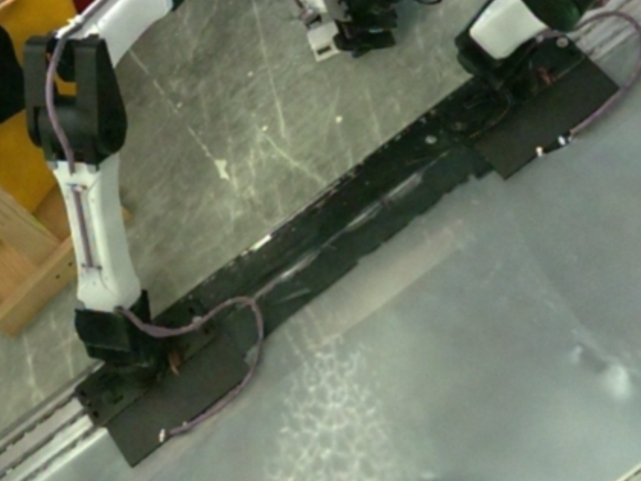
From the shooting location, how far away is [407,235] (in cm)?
140.3

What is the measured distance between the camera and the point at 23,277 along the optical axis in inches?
60.11

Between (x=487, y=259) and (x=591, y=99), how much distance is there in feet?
0.83

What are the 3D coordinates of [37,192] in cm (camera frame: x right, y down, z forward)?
(-39.5, -6.7, 151.6)

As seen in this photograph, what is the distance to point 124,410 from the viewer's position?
4.610 ft

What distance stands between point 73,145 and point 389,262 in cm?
43.3

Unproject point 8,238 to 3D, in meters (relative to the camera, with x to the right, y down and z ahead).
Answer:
(-0.400, -0.003, 1.392)

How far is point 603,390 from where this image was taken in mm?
1270

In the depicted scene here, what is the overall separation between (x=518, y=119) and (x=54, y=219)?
2.192 feet

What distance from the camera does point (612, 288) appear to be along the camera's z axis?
1311mm

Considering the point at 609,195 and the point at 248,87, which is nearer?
the point at 609,195

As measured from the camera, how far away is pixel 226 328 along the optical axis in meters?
1.42

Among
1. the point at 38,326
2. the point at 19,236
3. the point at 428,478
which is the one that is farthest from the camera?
the point at 38,326

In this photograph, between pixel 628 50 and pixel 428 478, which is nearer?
pixel 428 478

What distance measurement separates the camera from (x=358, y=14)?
4.623 ft

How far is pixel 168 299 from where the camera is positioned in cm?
146.2

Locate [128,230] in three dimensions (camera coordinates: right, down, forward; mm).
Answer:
(-269, -14, 1520)

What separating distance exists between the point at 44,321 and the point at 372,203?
48.4 centimetres

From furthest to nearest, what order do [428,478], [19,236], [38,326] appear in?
[38,326], [19,236], [428,478]

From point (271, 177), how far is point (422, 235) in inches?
9.26

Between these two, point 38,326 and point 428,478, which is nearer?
point 428,478

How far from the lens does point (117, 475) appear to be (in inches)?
54.31

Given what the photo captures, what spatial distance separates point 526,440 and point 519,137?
0.40 metres
